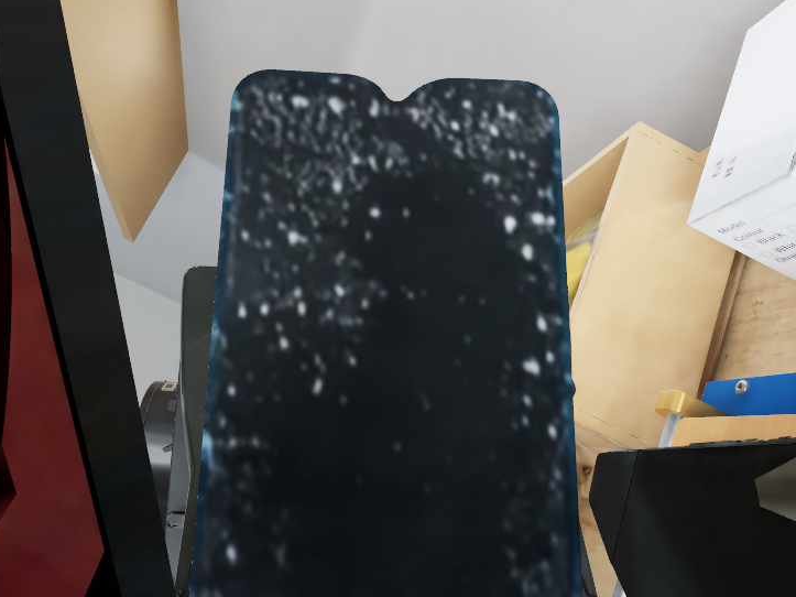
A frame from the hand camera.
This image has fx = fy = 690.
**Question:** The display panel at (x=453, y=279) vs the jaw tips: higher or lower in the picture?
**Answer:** Higher.

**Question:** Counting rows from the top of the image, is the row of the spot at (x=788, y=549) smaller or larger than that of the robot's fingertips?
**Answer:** Larger.

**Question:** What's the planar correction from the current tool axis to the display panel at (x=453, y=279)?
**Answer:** 19 mm to the right / 17 mm up.

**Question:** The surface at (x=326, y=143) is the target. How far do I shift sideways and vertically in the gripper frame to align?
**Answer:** 8 mm to the left / 41 mm up.

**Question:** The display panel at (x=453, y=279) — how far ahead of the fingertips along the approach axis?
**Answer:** Approximately 31 mm.

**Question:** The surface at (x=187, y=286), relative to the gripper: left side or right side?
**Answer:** Left.

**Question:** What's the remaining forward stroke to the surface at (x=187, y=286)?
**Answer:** Approximately 93 mm.

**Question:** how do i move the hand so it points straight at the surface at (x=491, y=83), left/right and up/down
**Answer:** 29 mm to the right / 51 mm up.

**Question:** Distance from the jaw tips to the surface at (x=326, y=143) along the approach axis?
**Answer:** Approximately 50 mm.

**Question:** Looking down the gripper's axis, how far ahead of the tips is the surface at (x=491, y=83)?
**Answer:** Approximately 62 mm.

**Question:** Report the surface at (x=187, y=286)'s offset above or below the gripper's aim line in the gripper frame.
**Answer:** 16 mm down.

